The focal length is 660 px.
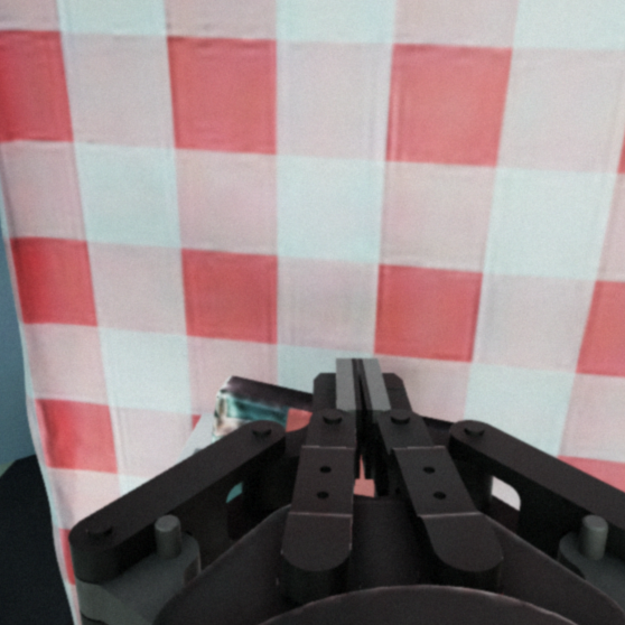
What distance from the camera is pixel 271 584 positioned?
11.9 centimetres

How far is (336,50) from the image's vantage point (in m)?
0.229

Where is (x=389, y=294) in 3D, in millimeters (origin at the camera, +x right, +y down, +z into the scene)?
(31, -7, 264)

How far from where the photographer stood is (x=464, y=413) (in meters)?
0.281

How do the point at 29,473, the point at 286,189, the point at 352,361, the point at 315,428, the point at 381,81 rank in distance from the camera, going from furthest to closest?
the point at 29,473
the point at 286,189
the point at 381,81
the point at 352,361
the point at 315,428

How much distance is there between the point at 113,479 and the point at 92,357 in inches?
2.72

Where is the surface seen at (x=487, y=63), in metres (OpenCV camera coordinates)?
(0.059, -0.084, 0.222)

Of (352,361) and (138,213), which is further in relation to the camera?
(138,213)

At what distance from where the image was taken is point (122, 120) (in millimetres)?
252

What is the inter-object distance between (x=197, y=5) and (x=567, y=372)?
19.7 centimetres

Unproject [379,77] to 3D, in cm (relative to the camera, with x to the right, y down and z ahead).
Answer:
(2.3, -8.2, 23.0)

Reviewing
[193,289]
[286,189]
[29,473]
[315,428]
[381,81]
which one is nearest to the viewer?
[315,428]

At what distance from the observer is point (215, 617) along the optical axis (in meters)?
0.112

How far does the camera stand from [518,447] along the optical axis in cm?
15.9

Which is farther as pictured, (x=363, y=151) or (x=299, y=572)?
(x=363, y=151)

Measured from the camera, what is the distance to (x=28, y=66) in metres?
0.249

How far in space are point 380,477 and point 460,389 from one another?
0.112 m

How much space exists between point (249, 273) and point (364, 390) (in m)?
0.098

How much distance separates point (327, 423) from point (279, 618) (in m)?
0.086

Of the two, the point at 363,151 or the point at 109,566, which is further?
the point at 363,151

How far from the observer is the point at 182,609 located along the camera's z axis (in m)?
0.114

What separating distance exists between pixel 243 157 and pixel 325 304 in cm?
6.7

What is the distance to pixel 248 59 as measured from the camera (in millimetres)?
235
